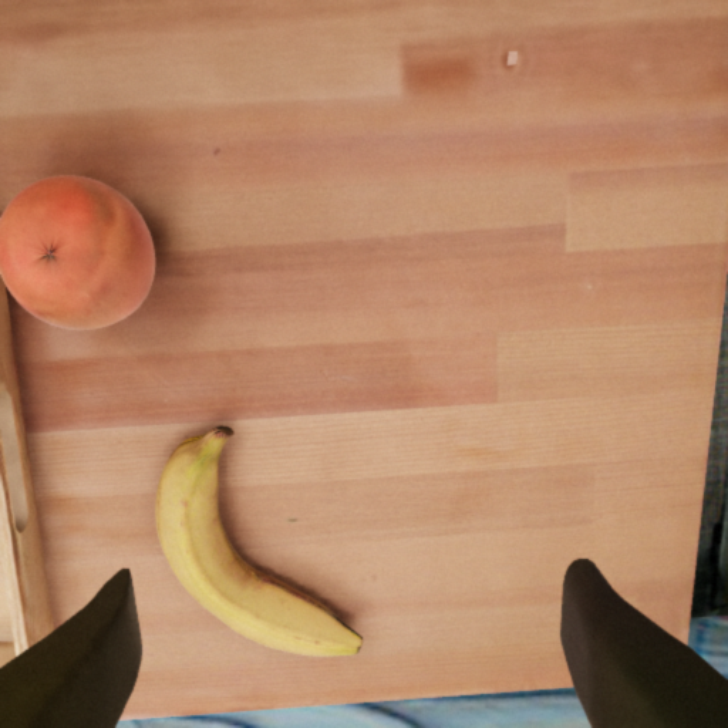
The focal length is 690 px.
how far to the large reddish-orange fruit from gripper tips in each direction
[cm] Format: JSON Use signs: + is right and down and forward.

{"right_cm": -14.0, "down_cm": -5.2, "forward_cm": 18.9}

Can you see if the banana is left of the fingertips? Format: JSON

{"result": true}

Gripper aimed at the point at (359, 132), within 5 cm? Format: JSON

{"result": false}

Would a 10 cm advance of the TCP along its approach vector fall short of the banana? Format: JSON

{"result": true}

Robot hand: nearer to the point at (501, 177) or to the point at (523, 637)? Format: JSON

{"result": "point at (501, 177)"}

If we only count the gripper's forward direction, how far is the point at (359, 132) from the fingertips (cm)? Format: JSON

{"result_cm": 26.6}

